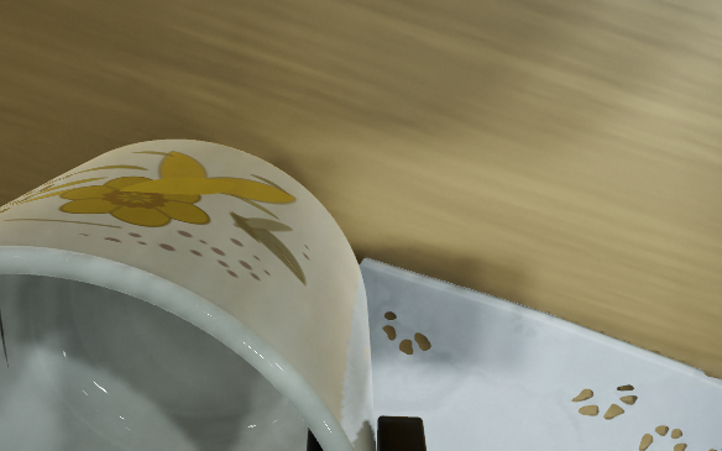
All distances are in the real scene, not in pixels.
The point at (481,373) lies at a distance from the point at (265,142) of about 7.9 cm.
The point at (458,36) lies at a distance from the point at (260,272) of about 10.1 cm.
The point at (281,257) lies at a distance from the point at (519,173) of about 9.4 cm.
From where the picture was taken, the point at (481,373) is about 26.6 cm away.
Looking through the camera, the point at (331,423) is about 14.0 cm away.
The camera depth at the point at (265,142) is 25.0 cm.
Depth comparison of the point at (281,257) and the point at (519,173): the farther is the point at (519,173).
